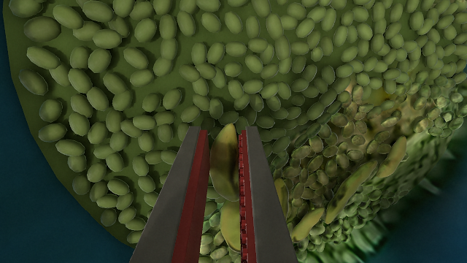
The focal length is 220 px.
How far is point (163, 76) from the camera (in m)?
0.113
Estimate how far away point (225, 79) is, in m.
0.118
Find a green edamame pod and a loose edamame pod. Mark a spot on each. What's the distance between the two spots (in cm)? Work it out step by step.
Green edamame pod: at (347, 184), depth: about 15.0 cm
Loose edamame pod: at (390, 164), depth: about 15.7 cm
Gap across the image: about 3.7 cm
Depth gap = 15.7 - 15.0 = 0.7 cm
Distance = sqrt(gap across the image^2 + depth gap^2) = sqrt(3.7^2 + 0.7^2) = 3.8 cm
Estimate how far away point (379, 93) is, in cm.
15.6
